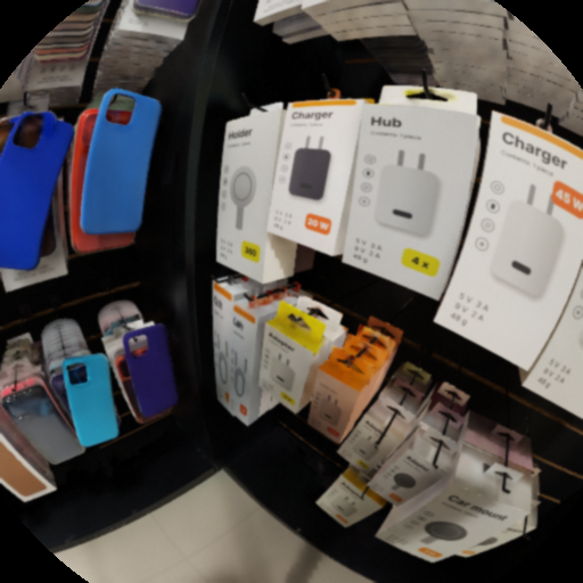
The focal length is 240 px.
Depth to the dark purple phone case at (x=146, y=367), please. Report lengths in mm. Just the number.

306

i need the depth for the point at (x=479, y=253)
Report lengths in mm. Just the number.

107

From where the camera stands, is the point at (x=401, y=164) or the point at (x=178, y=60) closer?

point at (x=401, y=164)

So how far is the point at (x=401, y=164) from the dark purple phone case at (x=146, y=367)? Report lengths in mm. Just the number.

386

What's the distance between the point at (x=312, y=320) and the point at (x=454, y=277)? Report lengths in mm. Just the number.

139

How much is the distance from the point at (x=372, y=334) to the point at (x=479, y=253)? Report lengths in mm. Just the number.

151

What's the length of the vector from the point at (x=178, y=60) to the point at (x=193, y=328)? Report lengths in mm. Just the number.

411

